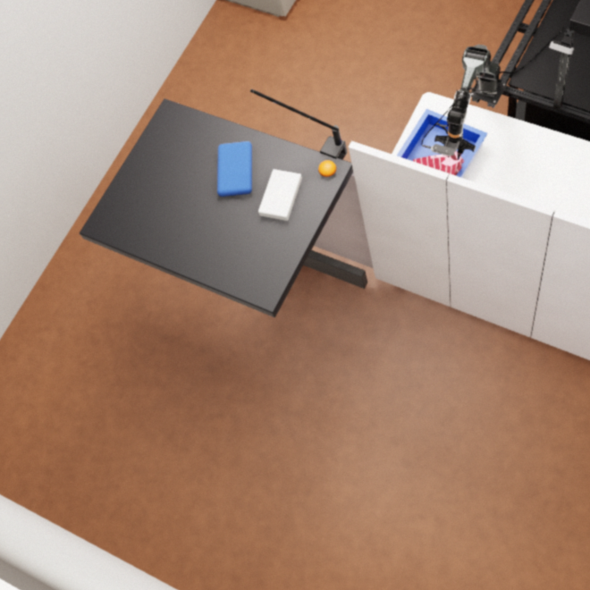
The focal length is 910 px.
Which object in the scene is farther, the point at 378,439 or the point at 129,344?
the point at 129,344

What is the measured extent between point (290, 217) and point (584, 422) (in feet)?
5.453

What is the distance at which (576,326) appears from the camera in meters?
3.889

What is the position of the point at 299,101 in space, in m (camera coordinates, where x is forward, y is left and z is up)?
(5.064, -0.022, 1.071)

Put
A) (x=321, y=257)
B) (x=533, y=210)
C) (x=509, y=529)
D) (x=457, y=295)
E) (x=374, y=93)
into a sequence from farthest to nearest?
(x=374, y=93), (x=321, y=257), (x=457, y=295), (x=509, y=529), (x=533, y=210)

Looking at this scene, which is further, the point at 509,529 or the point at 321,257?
the point at 321,257

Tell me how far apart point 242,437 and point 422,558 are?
3.278 feet

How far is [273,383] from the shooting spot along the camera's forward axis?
14.449 feet

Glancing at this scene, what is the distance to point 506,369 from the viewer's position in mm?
4236

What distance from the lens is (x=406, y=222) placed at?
3.775m

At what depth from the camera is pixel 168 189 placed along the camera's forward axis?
3.714 meters

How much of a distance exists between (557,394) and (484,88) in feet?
4.652

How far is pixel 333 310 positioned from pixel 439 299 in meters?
0.526

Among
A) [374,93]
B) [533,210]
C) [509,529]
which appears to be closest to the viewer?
[533,210]

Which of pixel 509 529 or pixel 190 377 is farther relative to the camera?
pixel 190 377

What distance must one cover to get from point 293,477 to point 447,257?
1235mm

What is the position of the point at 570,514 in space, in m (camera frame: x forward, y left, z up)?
(3.921, -1.194, -0.950)

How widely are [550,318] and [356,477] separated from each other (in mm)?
1123

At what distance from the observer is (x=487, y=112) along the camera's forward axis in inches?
155.45

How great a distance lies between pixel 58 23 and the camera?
4.291 metres

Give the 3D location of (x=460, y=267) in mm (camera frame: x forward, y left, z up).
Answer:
(3915, -713, 117)

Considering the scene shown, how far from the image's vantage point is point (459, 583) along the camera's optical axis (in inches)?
152.88

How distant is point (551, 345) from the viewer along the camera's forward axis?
4194 millimetres
